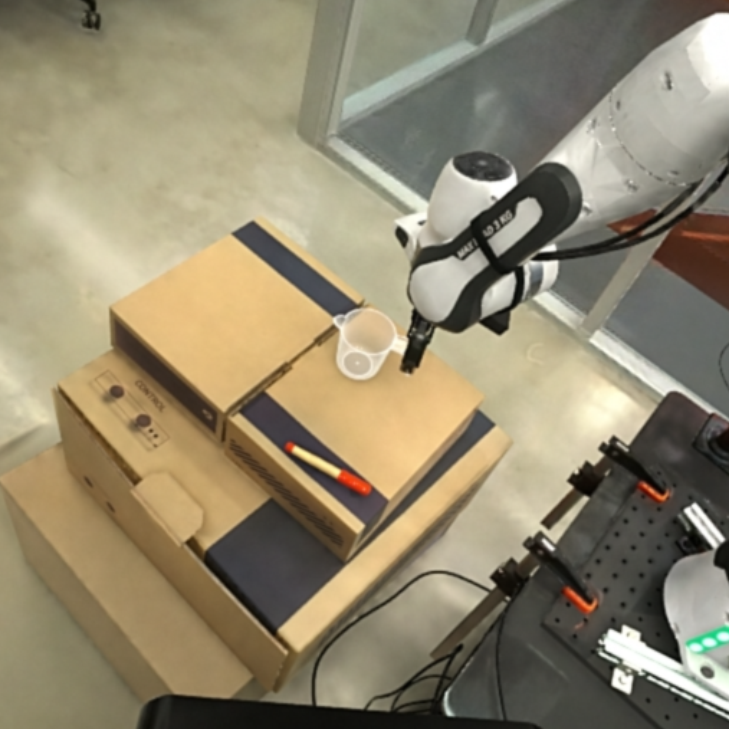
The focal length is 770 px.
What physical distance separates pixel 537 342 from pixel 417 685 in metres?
1.050

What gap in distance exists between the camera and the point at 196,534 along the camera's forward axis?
110.9 centimetres

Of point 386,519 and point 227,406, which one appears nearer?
point 227,406

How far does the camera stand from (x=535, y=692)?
0.861 meters

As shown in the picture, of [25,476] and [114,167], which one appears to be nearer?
[25,476]

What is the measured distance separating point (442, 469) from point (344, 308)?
11.95 inches

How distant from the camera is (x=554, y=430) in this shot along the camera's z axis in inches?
82.50

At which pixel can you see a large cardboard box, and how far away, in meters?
(236, 575), 1.087 meters

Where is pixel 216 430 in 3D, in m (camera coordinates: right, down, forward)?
(-0.220, 0.098, 1.166)

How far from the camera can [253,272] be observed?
49.34 inches

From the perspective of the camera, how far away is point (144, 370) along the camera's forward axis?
3.980 feet

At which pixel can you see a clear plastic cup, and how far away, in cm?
(361, 327), 117.9 cm

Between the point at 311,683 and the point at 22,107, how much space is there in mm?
1905

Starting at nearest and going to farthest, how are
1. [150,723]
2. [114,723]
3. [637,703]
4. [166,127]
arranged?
[150,723] → [637,703] → [114,723] → [166,127]

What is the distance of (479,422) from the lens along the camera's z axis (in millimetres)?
1315

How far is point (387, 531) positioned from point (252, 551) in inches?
7.98

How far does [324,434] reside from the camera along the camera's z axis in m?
1.116

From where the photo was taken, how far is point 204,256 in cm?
125.0

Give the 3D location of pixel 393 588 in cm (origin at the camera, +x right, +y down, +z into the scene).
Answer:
(6.5, 50.0, 174.6)
